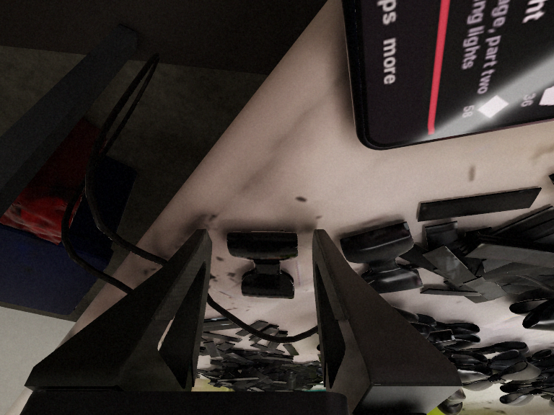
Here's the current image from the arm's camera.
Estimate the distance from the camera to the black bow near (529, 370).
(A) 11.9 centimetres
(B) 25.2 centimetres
(B)
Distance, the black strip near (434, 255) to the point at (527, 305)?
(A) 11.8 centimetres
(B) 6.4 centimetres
(A)
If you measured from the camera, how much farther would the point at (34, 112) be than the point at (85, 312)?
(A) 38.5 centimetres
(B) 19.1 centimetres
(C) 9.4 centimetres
(B)
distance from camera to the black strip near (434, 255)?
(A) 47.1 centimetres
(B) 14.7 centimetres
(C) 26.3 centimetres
(B)
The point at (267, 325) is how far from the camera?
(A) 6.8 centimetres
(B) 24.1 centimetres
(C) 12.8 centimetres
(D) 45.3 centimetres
(B)
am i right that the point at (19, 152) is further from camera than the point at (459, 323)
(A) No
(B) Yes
(B)
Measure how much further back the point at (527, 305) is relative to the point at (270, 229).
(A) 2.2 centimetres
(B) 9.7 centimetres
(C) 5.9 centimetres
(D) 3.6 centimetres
(C)
